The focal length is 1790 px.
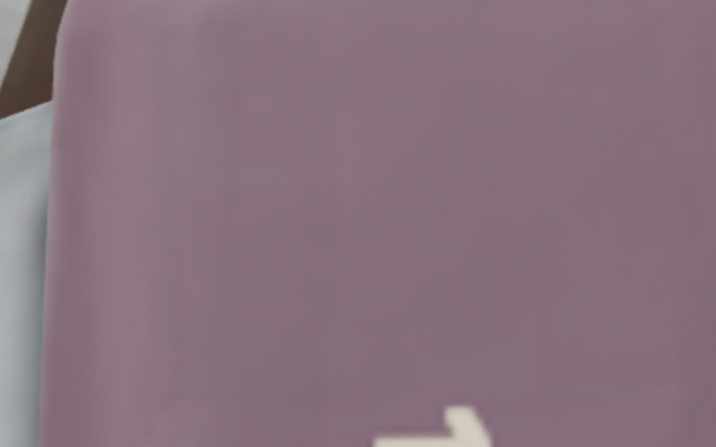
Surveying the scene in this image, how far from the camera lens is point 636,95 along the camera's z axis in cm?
9.9

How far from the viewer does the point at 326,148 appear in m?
0.098

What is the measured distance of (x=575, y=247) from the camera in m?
0.095

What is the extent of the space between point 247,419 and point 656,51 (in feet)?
0.100

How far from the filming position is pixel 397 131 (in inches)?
3.87

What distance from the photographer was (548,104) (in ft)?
0.323

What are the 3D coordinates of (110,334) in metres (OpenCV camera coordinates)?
(-0.013, 0.006, 0.096)

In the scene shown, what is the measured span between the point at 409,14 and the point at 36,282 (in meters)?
0.044

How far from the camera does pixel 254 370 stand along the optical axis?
3.69 inches

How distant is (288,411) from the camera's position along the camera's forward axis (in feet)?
0.305

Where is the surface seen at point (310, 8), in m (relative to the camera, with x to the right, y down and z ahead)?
(-0.003, -0.012, 0.101)

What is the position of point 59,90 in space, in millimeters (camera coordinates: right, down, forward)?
(-17, -8, 105)

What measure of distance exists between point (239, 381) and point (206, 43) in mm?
20

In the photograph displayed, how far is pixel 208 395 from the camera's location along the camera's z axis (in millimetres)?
94

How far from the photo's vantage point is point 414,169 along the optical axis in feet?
0.320

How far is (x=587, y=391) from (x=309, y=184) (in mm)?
19

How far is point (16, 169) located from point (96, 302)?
0.131 feet

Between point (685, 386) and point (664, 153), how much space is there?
0.013 metres
